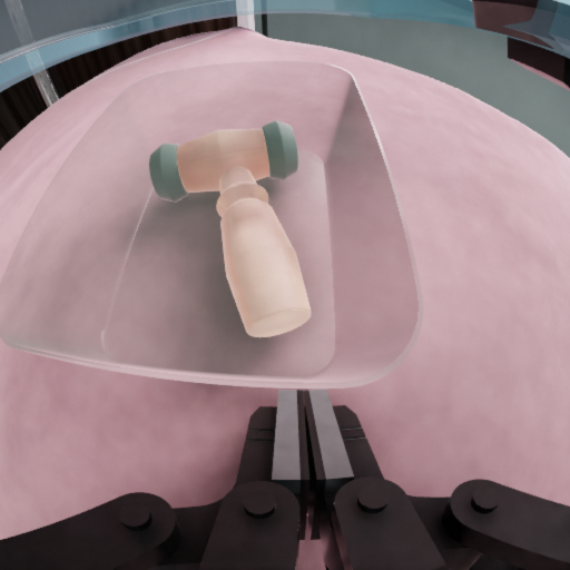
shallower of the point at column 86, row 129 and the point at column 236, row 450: The point at column 236, row 450.
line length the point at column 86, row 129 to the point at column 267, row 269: 9 in.
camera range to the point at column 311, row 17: 44 in.
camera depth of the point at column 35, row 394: 3 in.
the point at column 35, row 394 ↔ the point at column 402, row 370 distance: 6 in.
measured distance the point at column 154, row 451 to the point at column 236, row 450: 1 in.
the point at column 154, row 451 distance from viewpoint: 3 in.
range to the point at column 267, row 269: 3 in.
